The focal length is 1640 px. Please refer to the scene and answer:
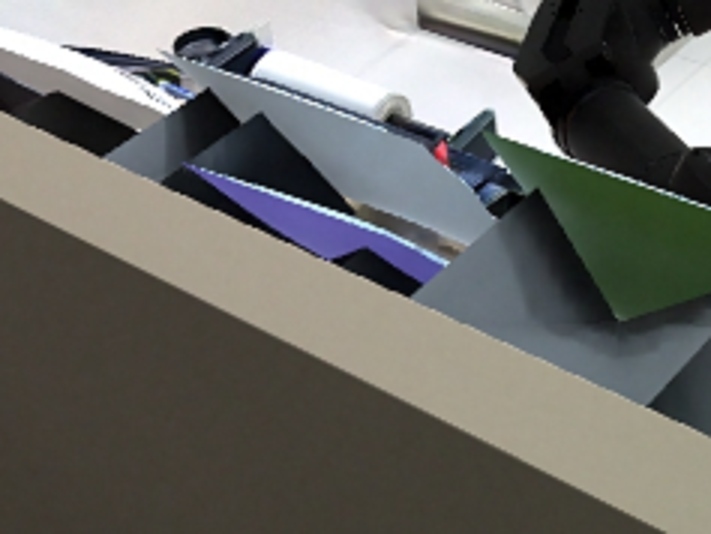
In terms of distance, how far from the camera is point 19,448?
725mm

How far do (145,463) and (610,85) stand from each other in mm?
841

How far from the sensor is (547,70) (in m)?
1.388

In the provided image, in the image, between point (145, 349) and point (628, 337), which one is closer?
point (145, 349)

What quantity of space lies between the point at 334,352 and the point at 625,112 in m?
0.884

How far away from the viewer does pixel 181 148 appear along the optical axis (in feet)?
3.374

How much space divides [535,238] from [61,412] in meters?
0.317

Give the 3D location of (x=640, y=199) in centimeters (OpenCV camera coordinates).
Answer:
(15.0, -3.6, 85.6)

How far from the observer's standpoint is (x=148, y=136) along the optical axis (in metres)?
1.015

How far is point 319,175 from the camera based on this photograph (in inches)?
42.75

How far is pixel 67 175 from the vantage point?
616 mm

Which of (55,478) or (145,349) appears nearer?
(145,349)

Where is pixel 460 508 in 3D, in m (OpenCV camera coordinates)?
(0.033, 0.075, 0.514)

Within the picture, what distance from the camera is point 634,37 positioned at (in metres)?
1.451

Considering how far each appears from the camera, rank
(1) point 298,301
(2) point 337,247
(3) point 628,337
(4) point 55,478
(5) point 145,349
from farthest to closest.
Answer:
(2) point 337,247 → (3) point 628,337 → (4) point 55,478 → (5) point 145,349 → (1) point 298,301

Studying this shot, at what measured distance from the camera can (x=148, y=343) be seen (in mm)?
592

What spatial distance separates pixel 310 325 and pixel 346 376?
2.7 centimetres

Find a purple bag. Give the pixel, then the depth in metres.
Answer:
(325,223), 0.927 metres
